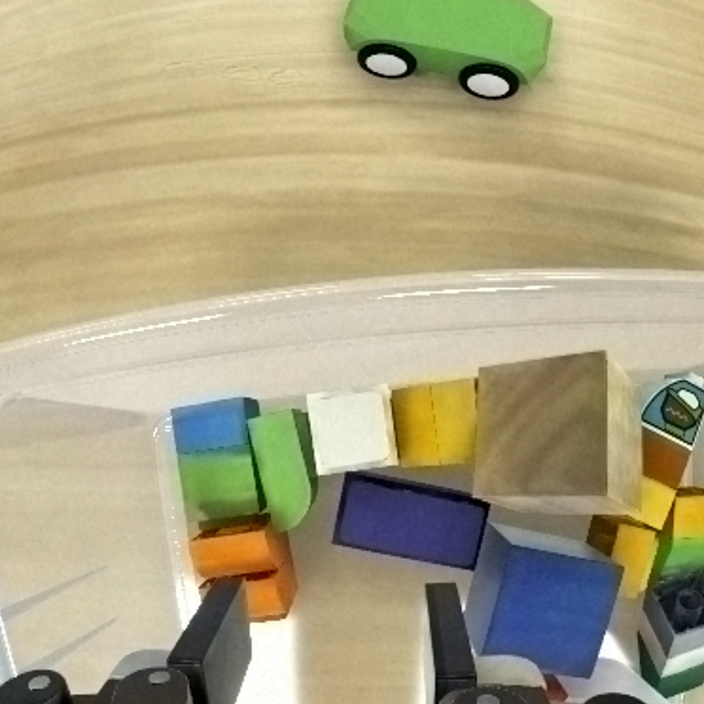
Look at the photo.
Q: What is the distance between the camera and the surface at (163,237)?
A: Maybe 27.4 cm.
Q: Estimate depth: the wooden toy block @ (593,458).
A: Roughly 16.8 cm.
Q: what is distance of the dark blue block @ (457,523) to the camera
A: Around 22.6 cm.
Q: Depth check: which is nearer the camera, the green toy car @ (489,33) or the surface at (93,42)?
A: The nearer one is the green toy car @ (489,33).
